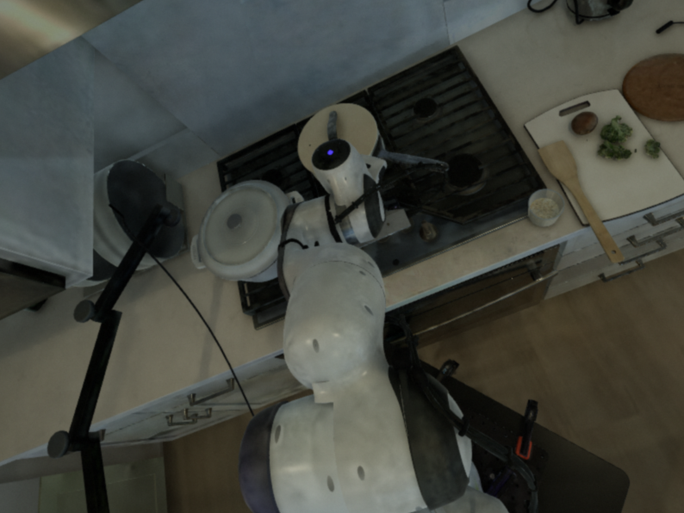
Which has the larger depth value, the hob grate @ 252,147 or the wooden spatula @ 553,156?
hob grate

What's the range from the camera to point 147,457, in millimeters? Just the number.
1949

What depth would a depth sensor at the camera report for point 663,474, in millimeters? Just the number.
1517

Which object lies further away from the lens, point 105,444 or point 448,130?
point 105,444

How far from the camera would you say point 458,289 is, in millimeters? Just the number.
1082

